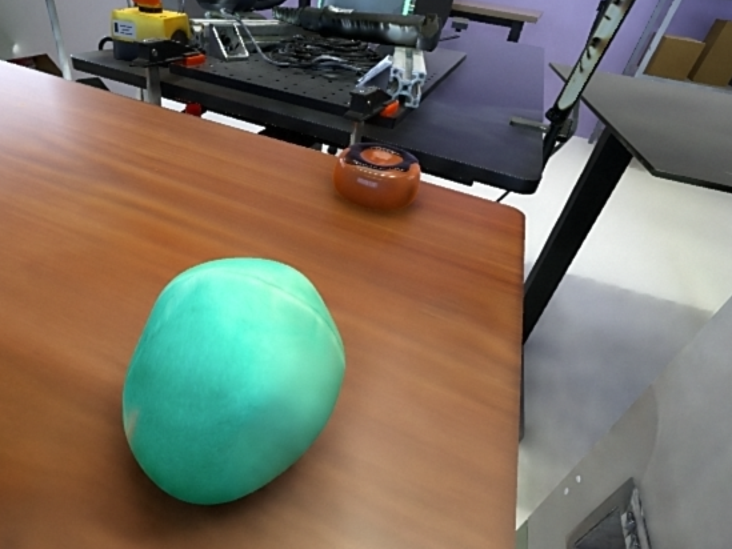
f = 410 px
[INFO] the long dark cylinder @ <382, 31> behind the green plushy @ <220, 421> (depth): 47.2 cm
[INFO] camera-to-point at <532, 275> distance: 116.0 cm
[INFO] distant one of the point at <388, 311>, the point at <271, 467>: The point at <388, 311>
[INFO] front-most of the point at <278, 521>, the point at <512, 232>: The point at <278, 521>
